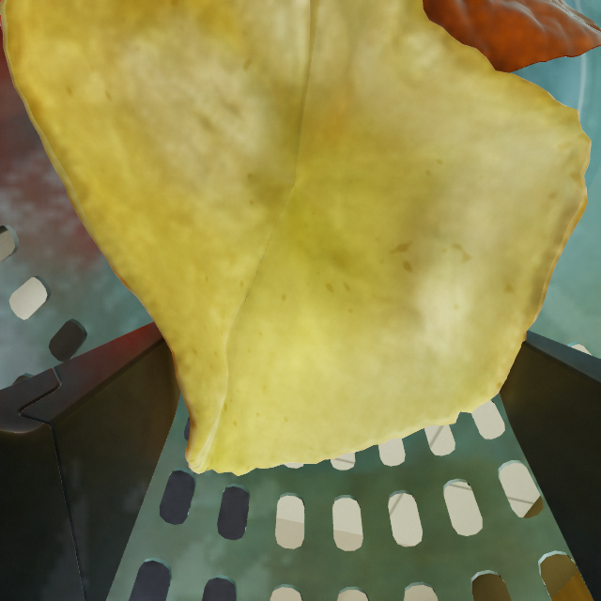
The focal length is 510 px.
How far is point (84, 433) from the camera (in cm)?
6.7
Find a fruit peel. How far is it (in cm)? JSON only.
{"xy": [318, 229], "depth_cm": 11.8}
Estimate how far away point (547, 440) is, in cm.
9.0
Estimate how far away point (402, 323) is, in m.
0.12
